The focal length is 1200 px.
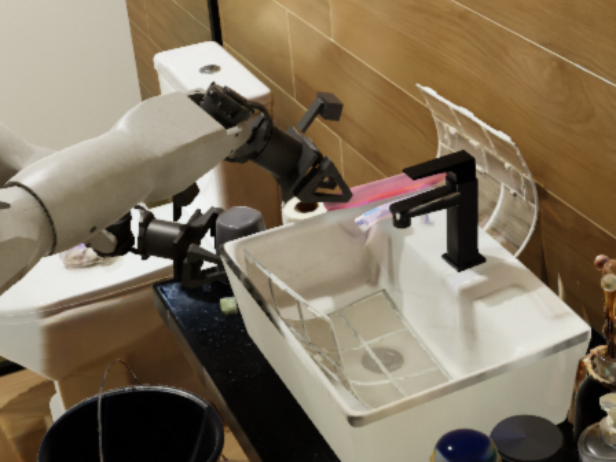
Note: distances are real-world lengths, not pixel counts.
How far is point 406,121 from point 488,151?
288mm

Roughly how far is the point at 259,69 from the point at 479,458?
163.6cm

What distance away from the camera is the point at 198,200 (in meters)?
2.628

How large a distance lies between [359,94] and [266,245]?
1.936ft

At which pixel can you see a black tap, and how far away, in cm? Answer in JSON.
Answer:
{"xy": [459, 241], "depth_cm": 150.3}

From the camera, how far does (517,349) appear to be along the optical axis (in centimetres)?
136.9

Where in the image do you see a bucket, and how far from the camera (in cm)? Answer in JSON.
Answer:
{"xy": [129, 455], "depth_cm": 236.8}

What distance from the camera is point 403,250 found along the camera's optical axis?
1.605 meters

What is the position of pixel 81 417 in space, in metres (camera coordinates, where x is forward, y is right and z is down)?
(2.280, -0.431, 0.355)

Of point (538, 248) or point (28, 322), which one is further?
point (28, 322)

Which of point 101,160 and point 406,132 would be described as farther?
point 406,132

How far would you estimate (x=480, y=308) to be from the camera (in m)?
1.443

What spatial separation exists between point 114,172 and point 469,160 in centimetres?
42.6

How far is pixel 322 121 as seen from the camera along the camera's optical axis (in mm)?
2367

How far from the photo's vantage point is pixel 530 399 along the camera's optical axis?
4.595ft

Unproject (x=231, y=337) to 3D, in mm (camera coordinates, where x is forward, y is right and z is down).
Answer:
(1665, -106, 148)

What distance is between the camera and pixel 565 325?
4.573ft

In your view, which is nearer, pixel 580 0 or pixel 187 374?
pixel 580 0

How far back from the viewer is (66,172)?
1.338 meters
